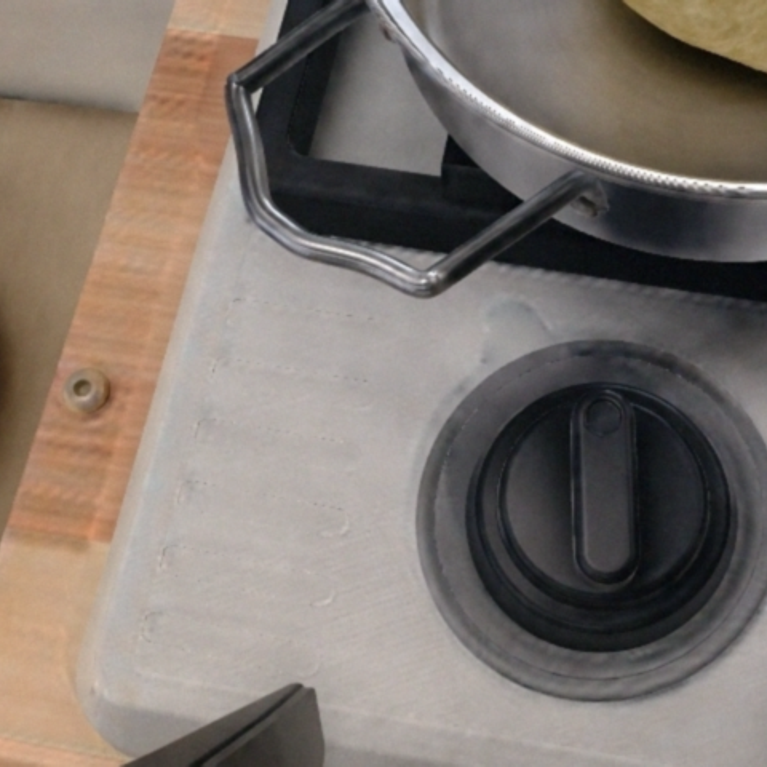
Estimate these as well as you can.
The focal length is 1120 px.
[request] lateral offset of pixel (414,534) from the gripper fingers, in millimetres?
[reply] 19 mm left.
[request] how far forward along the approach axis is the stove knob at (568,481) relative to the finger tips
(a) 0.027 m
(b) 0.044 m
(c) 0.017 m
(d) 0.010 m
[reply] (a) 0.027 m
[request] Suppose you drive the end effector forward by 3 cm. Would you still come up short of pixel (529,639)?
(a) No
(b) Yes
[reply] (a) No
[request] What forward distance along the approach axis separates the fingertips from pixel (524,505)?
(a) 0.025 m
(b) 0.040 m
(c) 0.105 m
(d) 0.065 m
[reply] (a) 0.025 m
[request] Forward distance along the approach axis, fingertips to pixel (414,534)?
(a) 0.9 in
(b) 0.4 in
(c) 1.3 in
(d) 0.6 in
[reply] (c) 1.3 in
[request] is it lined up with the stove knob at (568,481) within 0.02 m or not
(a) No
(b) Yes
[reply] (b) Yes
